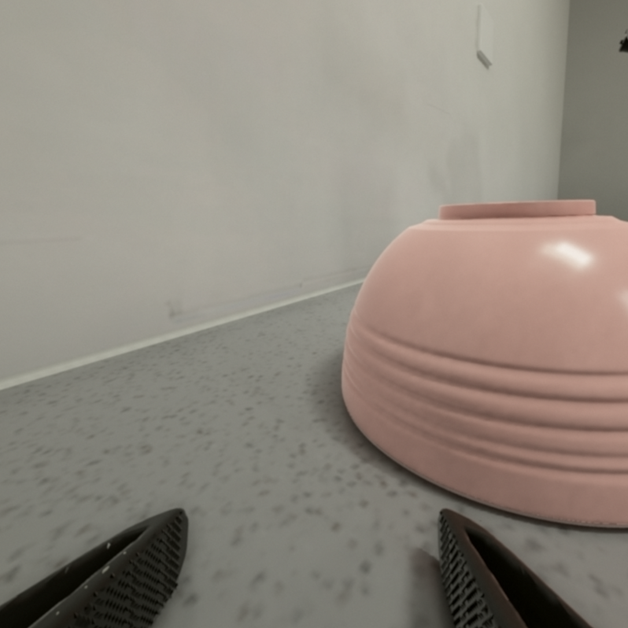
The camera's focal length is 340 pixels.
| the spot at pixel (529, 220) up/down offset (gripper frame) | Up 8.1 cm. |
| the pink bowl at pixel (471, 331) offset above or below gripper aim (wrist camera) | Up 4.6 cm. |
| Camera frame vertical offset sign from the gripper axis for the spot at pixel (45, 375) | Up. |
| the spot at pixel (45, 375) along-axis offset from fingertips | 9.9 cm. |
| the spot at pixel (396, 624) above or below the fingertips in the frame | Below. |
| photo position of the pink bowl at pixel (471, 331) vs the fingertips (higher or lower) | Higher. |
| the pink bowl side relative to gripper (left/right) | Right. |
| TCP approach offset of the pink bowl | 1.2 cm. |
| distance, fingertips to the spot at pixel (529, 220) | 10.7 cm. |
